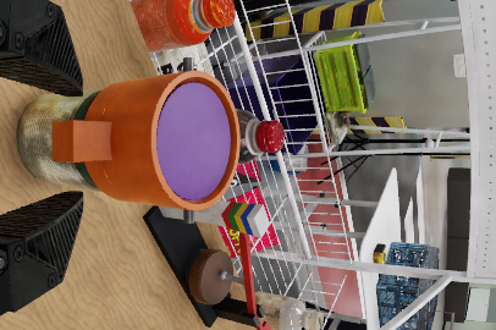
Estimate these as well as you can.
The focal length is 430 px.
Q: Say whether the arm needs to shift left or right to align with the orange container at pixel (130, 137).
A: right
Q: My fingers vs the disc: how far apart, left to right, in mm? Use signs: + is right.
A: 58
Q: The puck: lateral and vertical shift needed to align the TCP, in mm? Count right and up as positive.
A: [23, -134]
Q: Robot, how far forward along the gripper's pointing direction is the orange container from your fingertips, in mm?
A: 6
Q: How much does the wrist need to advance for the fingertips to be even with the disc, in mm?
A: 41
Q: How far to go forward till I'm level with the puck, in mm?
A: 217
